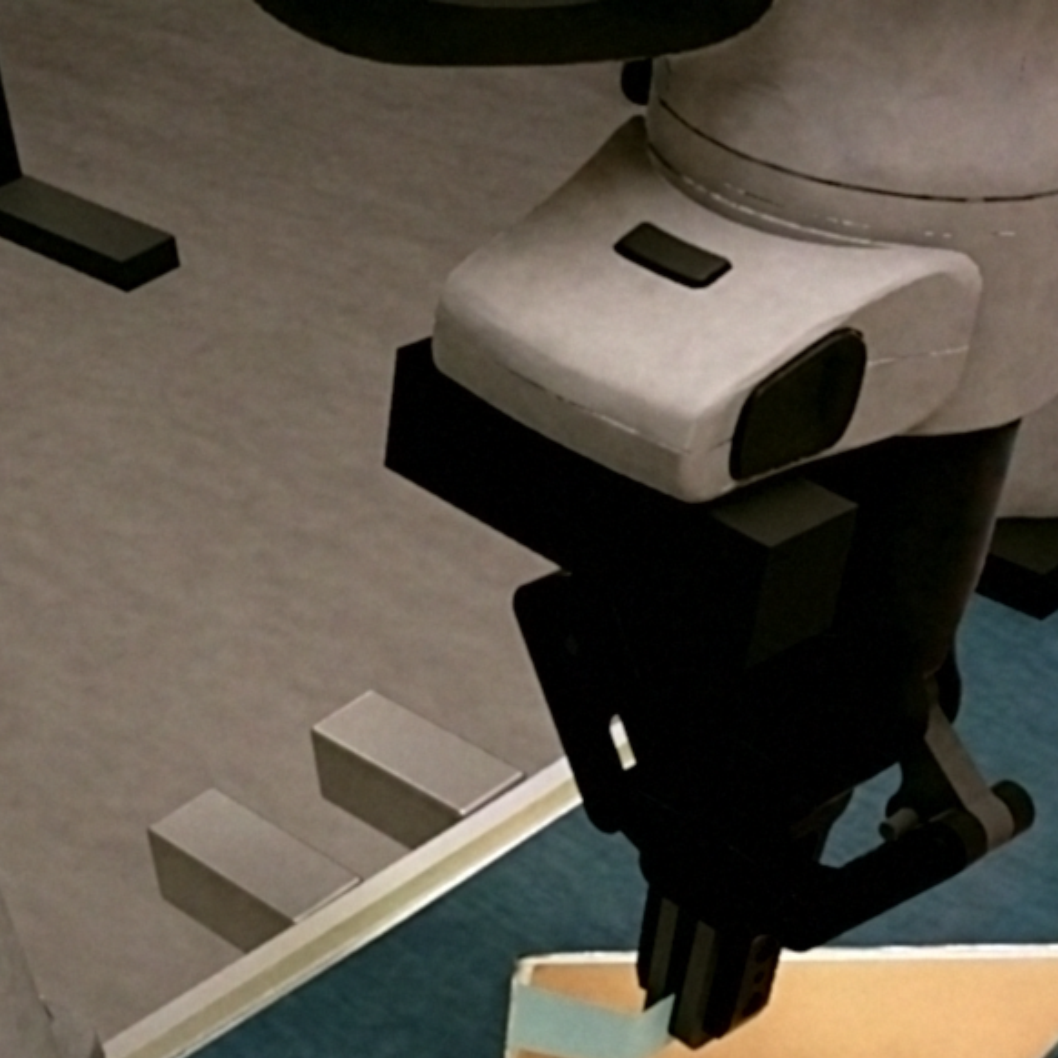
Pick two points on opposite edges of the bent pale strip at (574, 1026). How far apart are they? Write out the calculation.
Actual span ≈ 3.6 cm
Edges: (512, 1022), (668, 1034)
Apparent span = √((668 - 512)² + (1034 - 1022)²) = 156 px
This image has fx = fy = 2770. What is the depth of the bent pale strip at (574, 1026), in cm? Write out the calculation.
Depth = focal length × actual span / apparent span = 2770 × 3.6 / 156 = 63.9 cm
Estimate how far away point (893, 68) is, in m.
0.47
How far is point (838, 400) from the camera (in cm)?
48.3
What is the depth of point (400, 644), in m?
2.23
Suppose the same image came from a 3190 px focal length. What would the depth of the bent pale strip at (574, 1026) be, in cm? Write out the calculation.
Depth = focal length × actual span / apparent span = 3190 × 3.6 / 156 = 73.6 cm
